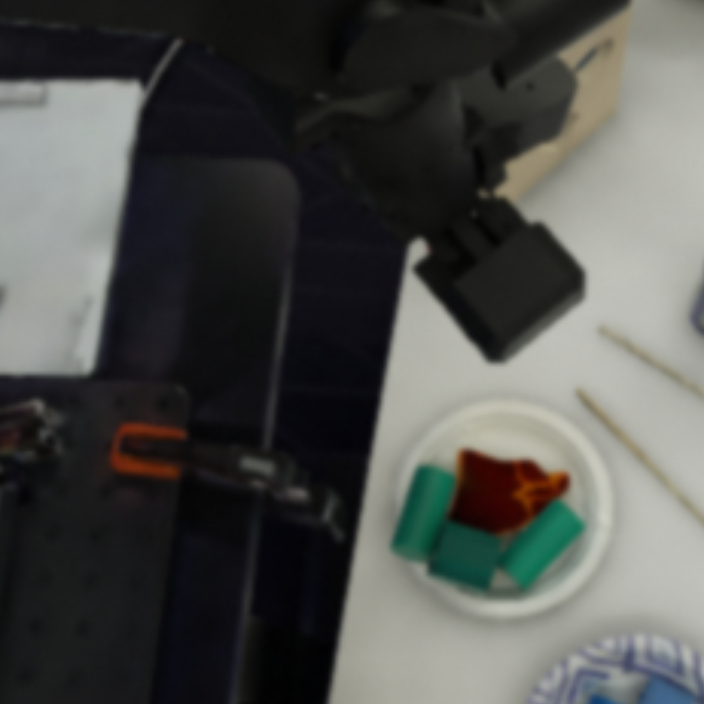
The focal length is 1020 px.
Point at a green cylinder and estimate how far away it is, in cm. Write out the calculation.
Position in the image: (434, 498)
Opposite edges: (408, 560), (438, 466)
Apparent size = √((438 − 408)² + (560 − 466)²) = 99 px
Real size ≈ 6.6 cm
Distance = focal length × real size ÷ apparent size = 1020 × 6.6 ÷ 99 = 68.0 cm
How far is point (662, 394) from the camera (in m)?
0.747
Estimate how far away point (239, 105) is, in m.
1.708
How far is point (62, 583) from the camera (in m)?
0.554
